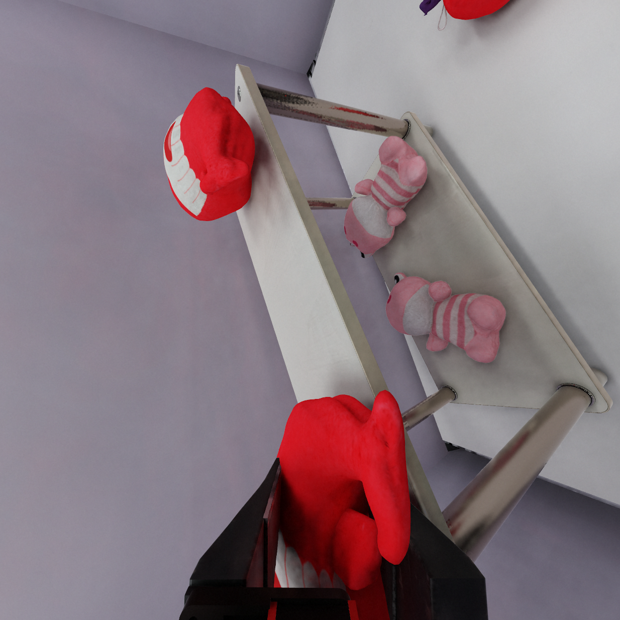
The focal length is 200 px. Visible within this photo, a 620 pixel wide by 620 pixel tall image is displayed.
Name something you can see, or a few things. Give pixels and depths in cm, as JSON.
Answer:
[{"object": "red stuffed toy", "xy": [191, 149], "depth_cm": 19.4}, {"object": "pink stuffed toy", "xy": [382, 199], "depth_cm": 35.2}]

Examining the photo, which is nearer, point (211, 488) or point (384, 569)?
point (384, 569)

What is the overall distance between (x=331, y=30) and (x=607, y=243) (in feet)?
2.496

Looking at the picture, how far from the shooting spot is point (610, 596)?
245 mm

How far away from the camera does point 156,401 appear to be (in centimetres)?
31.2

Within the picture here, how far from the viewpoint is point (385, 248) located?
449 mm

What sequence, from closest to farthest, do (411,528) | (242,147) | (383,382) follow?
(411,528), (383,382), (242,147)

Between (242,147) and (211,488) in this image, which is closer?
(242,147)

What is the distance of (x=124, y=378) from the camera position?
30.3cm

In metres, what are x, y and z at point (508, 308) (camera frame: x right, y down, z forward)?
(0.277, -0.002, 0.291)

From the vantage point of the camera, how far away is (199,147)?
6.89 inches

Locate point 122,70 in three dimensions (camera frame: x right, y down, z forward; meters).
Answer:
(-0.411, -0.519, 0.415)

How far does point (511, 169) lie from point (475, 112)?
0.111 metres

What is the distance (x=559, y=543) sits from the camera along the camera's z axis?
0.987 feet

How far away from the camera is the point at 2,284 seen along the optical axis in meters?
0.273

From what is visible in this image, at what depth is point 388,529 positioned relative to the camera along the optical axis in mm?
76

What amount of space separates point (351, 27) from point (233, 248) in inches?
23.32

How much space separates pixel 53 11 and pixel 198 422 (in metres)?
0.872
